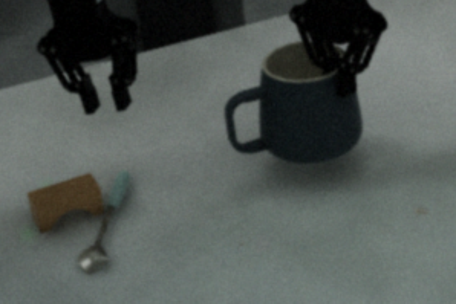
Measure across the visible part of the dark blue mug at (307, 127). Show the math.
Actual span ≈ 9.5 cm
Edges: (258, 86), (341, 155)
Span in pixels = √((341 - 258)² + (155 - 86)²) = 108 px
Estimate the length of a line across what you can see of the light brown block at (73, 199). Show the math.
Actual span ≈ 6.3 cm
Edges: (32, 213), (100, 191)
Span in pixels = √((100 - 32)² + (213 - 191)²) = 71 px
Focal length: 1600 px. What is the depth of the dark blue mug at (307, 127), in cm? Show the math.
Depth = focal length × actual span / span in pixels = 1600 × 9.5 / 108 = 140.7 cm
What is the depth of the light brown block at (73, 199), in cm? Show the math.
Depth = focal length × actual span / span in pixels = 1600 × 6.3 / 71 = 142.0 cm
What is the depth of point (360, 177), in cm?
142.5
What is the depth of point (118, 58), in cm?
139.4
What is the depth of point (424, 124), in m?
1.493
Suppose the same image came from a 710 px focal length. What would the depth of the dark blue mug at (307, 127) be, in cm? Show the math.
Depth = focal length × actual span / span in pixels = 710 × 9.5 / 108 = 62.5 cm
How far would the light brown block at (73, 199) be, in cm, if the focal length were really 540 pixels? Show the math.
Depth = focal length × actual span / span in pixels = 540 × 6.3 / 71 = 47.9 cm
